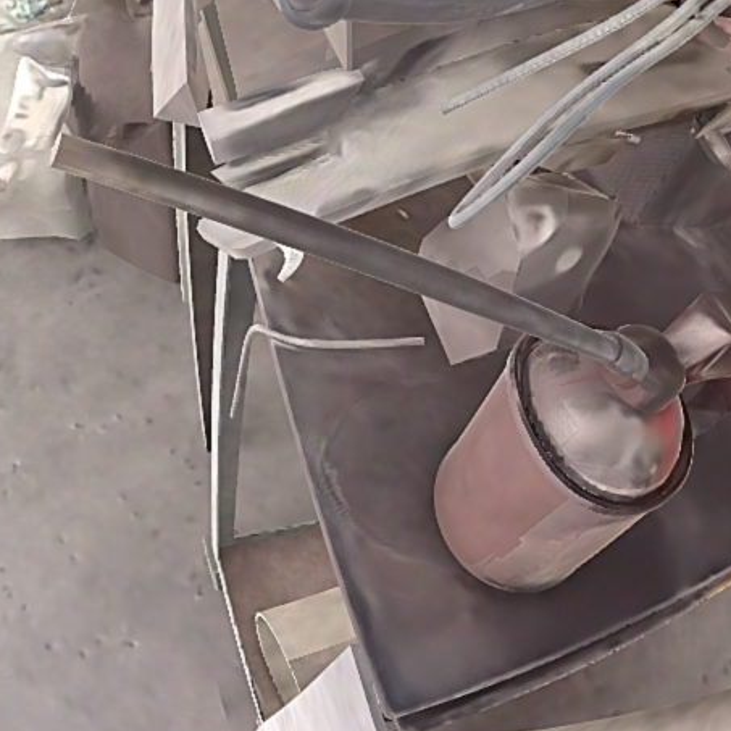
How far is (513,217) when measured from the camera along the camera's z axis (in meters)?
0.206

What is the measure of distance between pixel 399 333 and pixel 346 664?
0.529 feet

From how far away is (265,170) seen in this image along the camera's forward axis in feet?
0.659

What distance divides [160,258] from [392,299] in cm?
116.0

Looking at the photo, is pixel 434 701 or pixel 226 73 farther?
pixel 226 73

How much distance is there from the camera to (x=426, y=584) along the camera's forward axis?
0.216 m

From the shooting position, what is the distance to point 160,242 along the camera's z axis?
129.0 centimetres

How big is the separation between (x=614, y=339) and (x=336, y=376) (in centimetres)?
13.7

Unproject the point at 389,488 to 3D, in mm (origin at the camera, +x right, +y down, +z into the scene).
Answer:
(9, 48, 237)

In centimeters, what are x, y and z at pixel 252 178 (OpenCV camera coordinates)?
(-3.9, -6.4, 20.1)

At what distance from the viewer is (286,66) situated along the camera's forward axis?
205mm

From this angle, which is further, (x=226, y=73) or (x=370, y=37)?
(x=226, y=73)

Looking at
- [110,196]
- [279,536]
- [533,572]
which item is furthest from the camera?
[110,196]

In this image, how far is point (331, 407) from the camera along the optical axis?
253mm

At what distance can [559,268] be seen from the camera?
22.1 cm

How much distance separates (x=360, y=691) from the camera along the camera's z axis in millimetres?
255

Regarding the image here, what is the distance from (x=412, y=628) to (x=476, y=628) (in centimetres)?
2.5
